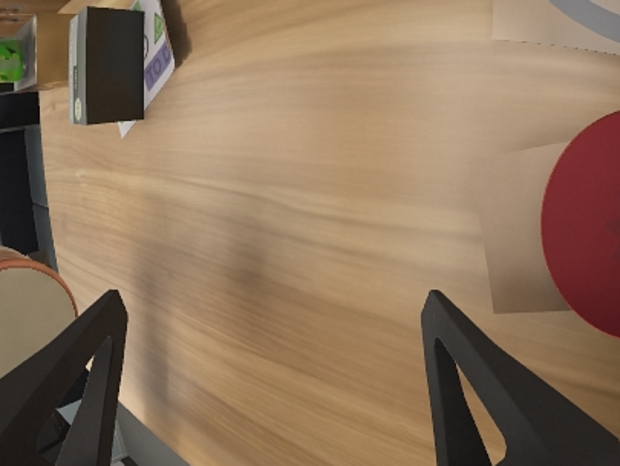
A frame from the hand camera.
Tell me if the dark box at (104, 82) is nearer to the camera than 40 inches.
Yes.
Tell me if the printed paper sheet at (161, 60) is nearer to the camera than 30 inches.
Yes.
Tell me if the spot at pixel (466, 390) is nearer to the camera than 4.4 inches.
No.
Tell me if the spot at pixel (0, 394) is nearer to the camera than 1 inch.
No.
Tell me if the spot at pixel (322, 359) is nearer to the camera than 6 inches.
No.
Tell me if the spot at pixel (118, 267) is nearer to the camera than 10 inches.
No.
